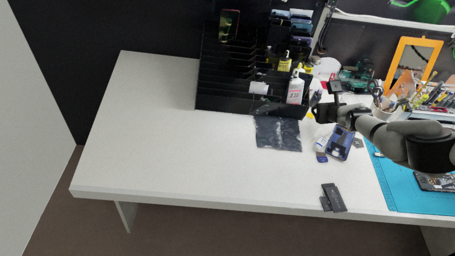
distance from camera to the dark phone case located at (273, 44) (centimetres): 106.9
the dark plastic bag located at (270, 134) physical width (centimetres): 16.1
